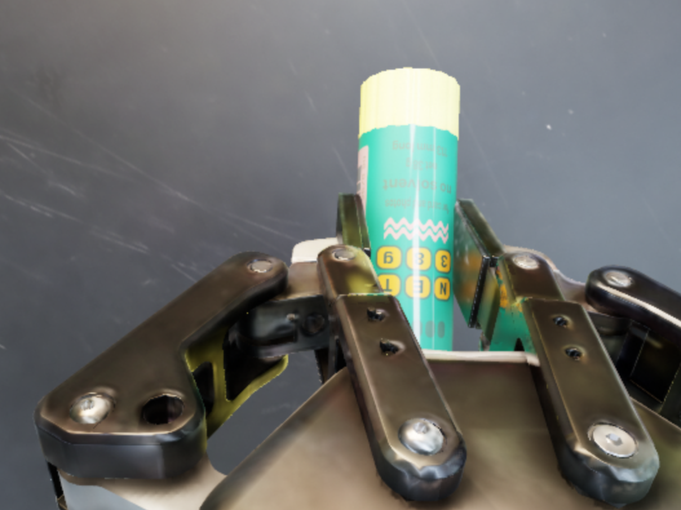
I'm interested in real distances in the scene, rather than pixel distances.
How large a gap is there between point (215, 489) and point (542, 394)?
0.167 ft

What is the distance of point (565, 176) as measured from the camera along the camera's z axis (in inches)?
11.59

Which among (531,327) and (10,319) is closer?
(531,327)

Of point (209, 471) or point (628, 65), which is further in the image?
point (628, 65)

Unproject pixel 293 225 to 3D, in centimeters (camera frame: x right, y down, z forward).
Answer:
(-2.5, -1.6, 29.3)

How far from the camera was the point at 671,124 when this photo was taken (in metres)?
0.29

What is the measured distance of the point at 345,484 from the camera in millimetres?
73

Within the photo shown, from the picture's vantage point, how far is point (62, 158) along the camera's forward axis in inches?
11.15

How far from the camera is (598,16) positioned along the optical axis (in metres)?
0.28

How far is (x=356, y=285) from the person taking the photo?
11.3 centimetres

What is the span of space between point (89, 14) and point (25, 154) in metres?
0.08

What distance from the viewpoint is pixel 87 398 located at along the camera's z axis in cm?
8.1

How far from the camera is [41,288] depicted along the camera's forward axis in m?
0.29

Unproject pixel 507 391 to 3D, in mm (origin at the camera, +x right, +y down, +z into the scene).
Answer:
(27, 22, 91)

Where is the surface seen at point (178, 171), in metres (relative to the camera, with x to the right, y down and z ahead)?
(-0.083, -0.043, 0.286)

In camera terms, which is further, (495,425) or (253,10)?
(253,10)

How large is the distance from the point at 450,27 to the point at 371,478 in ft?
0.84

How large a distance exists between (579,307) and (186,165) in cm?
22.7

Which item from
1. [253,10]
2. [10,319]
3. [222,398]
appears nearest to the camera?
[222,398]

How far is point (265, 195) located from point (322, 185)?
0.03m

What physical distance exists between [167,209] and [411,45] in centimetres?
15.0

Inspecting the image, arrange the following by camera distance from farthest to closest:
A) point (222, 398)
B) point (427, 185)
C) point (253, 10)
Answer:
point (253, 10)
point (427, 185)
point (222, 398)

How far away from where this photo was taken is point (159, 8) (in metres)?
0.27
